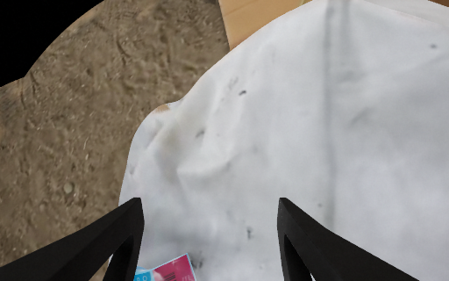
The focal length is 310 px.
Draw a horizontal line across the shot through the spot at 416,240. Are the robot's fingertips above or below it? Above
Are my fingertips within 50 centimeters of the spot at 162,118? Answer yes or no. Yes
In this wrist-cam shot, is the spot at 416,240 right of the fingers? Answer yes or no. Yes
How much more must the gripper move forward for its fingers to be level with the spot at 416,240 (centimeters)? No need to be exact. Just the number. 6
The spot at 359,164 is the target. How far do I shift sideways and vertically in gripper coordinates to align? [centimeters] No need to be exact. right 11, down 4
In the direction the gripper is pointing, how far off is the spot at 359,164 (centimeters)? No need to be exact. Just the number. 11
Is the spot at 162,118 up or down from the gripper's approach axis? down
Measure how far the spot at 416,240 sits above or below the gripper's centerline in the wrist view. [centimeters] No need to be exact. down 8
